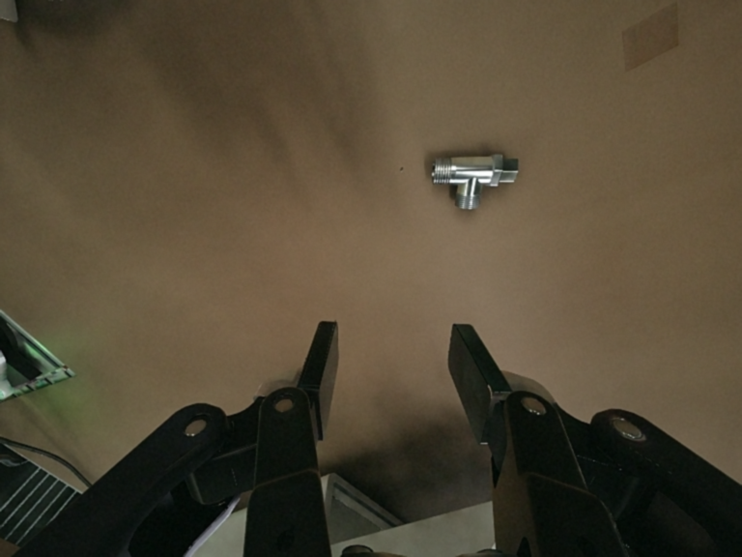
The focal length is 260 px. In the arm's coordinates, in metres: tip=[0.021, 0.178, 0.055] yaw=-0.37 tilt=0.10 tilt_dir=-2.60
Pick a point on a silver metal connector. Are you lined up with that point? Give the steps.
Silver metal connector: pixel (471, 178)
Spot straight below the gripper: (392, 239)
Error right in the image ≈ 0.055 m
Error up in the image ≈ 0.054 m
Image right, in the arm's axes = (cos(yaw), sin(yaw)) = (cos(-0.37), sin(-0.37)) = (0.932, -0.362)
Image up, in the arm's axes = (-sin(yaw), cos(yaw)) = (0.362, 0.932)
Move = error right * image right + error up * image up = 0.055 * (0.932, -0.362) + 0.054 * (0.362, 0.932) = (0.071, 0.030) m
New position = tip + move = (0.021, 0.178) + (0.071, 0.030) = (0.092, 0.208) m
Length of the move = sqrt(0.071^2 + 0.030^2) = 0.077 m
Lined up (within 0.02 m)? 0.077 >= 0.02, so no
